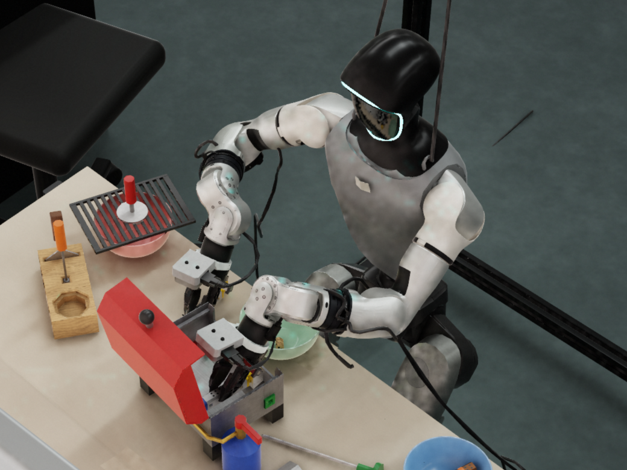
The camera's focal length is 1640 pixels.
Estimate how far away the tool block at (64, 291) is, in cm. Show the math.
Real size ≈ 7.3 cm
Endpoints: (45, 295), (90, 286)
Size in pixels = √((90 - 45)² + (295 - 286)²) = 46 px
Depth = focal length · real size / size in pixels = 1640 · 7.3 / 46 = 260.3 cm
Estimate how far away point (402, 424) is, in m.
2.50
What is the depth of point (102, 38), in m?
3.58
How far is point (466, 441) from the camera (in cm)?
241.3
